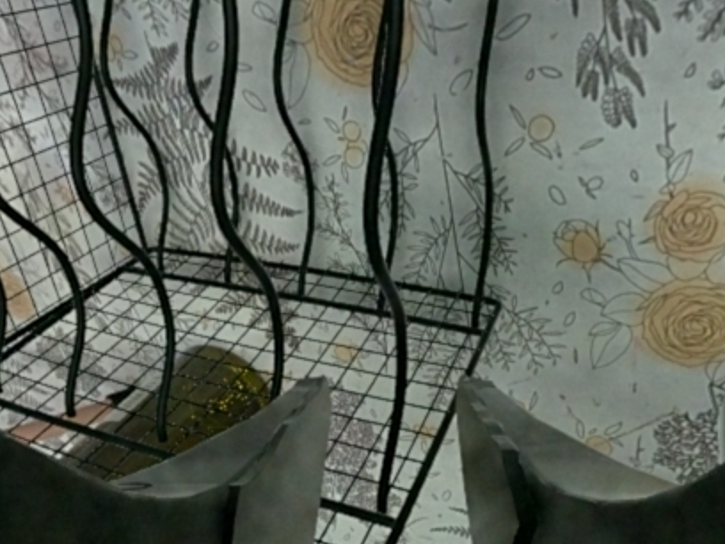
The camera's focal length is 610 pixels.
- camera range to the point at (164, 432): 201 millimetres
- real distance the black wire wine rack @ (391, 4) to the point at (283, 518): 98 millimetres
- the point at (601, 488) to the point at (562, 303) straight line: 201 millimetres
